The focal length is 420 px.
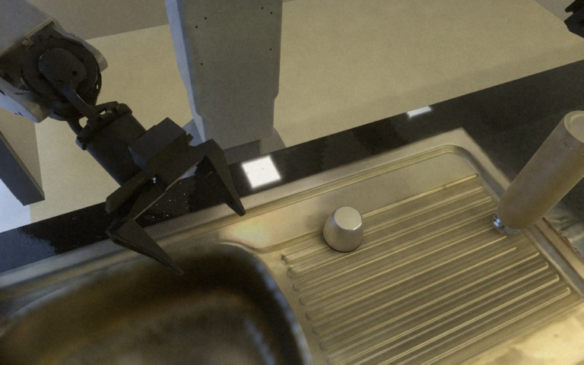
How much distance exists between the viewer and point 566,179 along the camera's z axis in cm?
56.1

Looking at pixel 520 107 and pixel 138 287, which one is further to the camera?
pixel 520 107

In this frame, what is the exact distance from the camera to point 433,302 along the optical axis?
627mm

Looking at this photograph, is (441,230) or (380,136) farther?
(380,136)

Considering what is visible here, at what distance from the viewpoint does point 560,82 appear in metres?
0.942

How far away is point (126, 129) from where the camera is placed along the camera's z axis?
0.408 m

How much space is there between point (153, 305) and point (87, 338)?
11.6 cm

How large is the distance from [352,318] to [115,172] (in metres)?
0.384

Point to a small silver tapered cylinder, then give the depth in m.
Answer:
(347,223), 0.637 m

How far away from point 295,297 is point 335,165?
25.5 cm

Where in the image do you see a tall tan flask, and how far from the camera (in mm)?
(525, 202), 621 mm

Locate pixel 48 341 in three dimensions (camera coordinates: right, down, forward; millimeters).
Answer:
(-374, 243, 646)

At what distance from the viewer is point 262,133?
987 millimetres

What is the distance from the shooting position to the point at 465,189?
75.6 cm

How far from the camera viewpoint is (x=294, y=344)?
0.604 m

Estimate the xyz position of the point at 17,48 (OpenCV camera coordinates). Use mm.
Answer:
(-280, -137, 430)

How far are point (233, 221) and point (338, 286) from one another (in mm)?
196

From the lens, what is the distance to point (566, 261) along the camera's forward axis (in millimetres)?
666

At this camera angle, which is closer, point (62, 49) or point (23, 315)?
point (62, 49)
